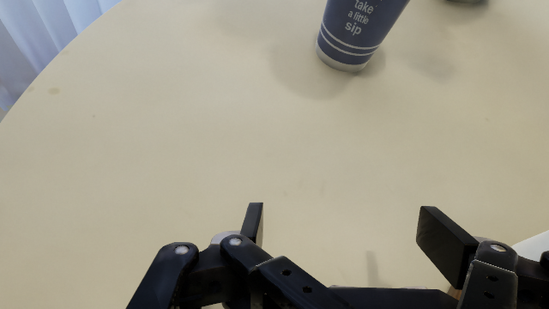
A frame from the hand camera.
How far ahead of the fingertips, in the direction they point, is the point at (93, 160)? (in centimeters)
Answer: 5.6 centimeters along the approach axis.
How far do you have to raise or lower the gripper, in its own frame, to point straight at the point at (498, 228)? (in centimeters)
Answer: Move 5.3 centimeters down.
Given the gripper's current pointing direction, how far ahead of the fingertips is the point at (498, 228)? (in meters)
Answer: 0.083 meters.
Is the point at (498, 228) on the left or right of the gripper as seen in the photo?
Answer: I'm going with right.
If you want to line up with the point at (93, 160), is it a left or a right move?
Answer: I'd say left.
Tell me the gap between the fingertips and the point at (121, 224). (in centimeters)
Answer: It measures 14.3 centimeters.
